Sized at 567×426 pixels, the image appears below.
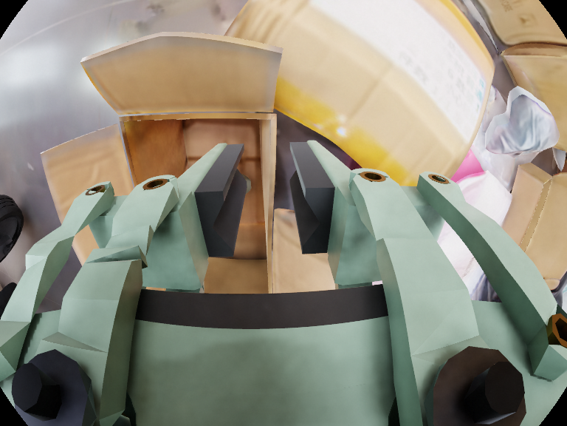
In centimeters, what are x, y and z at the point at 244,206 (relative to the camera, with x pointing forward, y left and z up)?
(24.6, 4.2, 0.7)

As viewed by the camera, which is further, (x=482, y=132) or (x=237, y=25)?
(x=482, y=132)

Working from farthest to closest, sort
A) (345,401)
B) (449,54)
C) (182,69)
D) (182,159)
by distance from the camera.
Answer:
(182,159) > (449,54) > (182,69) > (345,401)

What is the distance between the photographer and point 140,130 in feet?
0.410

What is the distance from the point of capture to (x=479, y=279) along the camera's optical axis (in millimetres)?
356

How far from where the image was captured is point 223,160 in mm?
76

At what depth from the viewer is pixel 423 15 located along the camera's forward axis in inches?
3.52

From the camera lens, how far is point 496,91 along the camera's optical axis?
177 millimetres

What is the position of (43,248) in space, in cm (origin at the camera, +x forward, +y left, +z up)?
(2.4, 4.2, -0.6)

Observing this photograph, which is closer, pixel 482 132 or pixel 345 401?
pixel 345 401

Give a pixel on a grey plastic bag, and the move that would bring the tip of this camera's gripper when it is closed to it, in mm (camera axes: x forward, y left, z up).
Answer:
(522,138), offset (44, -274, 62)

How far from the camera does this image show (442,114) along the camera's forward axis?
10.1 cm

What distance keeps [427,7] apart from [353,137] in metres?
0.122

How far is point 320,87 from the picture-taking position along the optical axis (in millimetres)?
101

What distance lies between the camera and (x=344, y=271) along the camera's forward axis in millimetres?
55

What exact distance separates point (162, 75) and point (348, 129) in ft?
0.312

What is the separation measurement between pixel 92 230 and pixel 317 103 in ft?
0.357

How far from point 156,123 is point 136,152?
39mm
